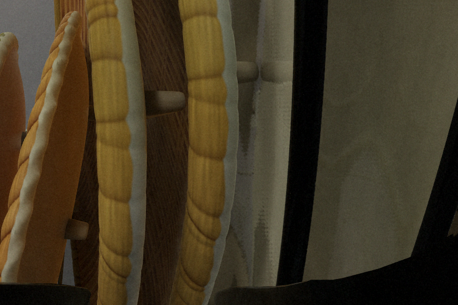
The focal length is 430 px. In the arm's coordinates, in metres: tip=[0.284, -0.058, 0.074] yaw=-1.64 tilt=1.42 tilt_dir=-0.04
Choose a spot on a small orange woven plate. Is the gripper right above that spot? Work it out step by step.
Small orange woven plate: pixel (68, 113)
Going straight down, the gripper lands: below the picture
Error right in the picture ≈ -0.031 m
Error up in the picture ≈ 0.073 m
Picture right, in the arm's axes = (cos(yaw), sin(yaw)) = (cos(-1.64), sin(-1.64)) = (-0.069, -0.998)
Picture up, in the arm's axes = (-sin(yaw), cos(yaw)) = (0.998, -0.069)
Move = error right × picture right + error up × picture up = -0.031 × (-0.069, -0.998) + 0.073 × (0.998, -0.069) = (0.075, 0.026) m
Goal = tip + move = (0.284, -0.058) + (0.075, 0.026) = (0.359, -0.032) m
Distance to move = √(0.075² + 0.026²) = 0.079 m
Lined up (within 0.02 m)? 0.079 ≥ 0.02, so no
